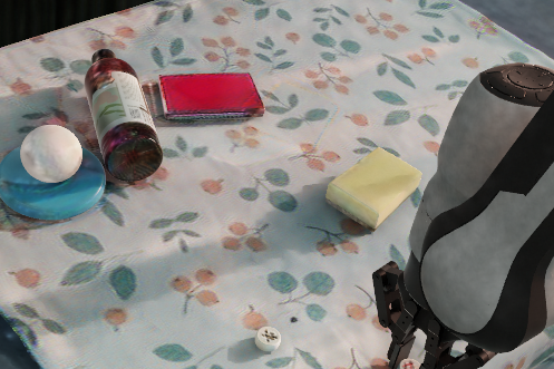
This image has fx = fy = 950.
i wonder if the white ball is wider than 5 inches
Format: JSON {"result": false}
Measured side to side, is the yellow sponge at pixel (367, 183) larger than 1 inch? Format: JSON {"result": true}
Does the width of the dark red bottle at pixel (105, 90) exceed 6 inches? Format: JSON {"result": false}
